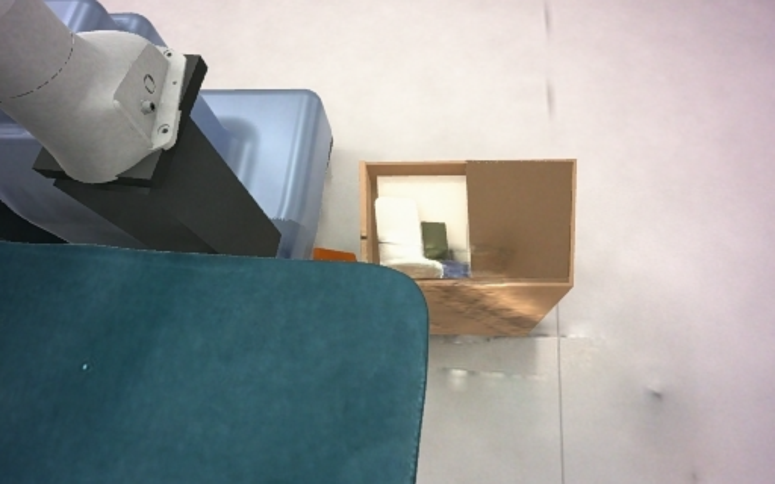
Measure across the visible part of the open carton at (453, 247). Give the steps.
Real size ≈ 38.9 cm
Edge pixels: (360, 247), (574, 247)
Size in pixels = 574 − 360 = 214 px
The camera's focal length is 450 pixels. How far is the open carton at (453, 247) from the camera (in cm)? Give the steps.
Distance = focal length × real size ÷ size in pixels = 450 × 38.9 ÷ 214 = 81.8 cm
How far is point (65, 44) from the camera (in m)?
0.462
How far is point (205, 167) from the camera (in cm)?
70.5
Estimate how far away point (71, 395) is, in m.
0.488
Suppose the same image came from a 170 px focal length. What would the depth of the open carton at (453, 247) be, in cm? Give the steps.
Distance = focal length × real size ÷ size in pixels = 170 × 38.9 ÷ 214 = 30.9 cm
